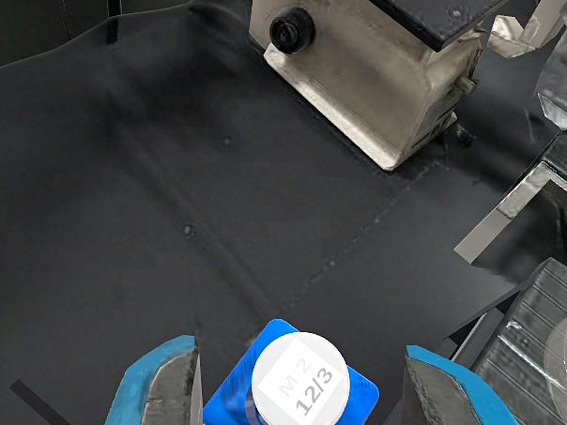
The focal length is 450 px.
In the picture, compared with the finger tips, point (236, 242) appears higher.
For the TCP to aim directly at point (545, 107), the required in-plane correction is 7.7in to the right and 2.9in up.
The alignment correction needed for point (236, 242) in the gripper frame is 2.5in to the left and 2.1in down.
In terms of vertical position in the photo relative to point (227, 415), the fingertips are further up.
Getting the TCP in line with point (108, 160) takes 7.7in to the left and 0.7in up.
